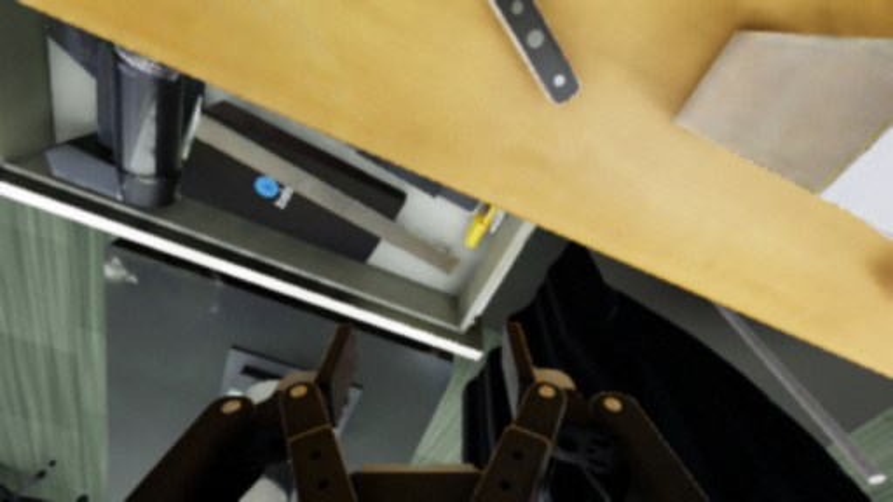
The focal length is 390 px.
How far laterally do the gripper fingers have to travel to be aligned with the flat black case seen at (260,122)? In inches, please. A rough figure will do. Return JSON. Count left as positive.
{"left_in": 7}
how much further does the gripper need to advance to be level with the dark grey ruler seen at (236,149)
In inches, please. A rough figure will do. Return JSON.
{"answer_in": 10}
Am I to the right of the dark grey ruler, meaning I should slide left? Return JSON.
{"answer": true}
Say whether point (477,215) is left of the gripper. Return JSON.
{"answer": false}
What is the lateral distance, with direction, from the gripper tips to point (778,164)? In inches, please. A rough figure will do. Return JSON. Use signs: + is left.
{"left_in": -6}
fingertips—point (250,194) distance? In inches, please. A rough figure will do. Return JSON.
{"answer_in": 13}
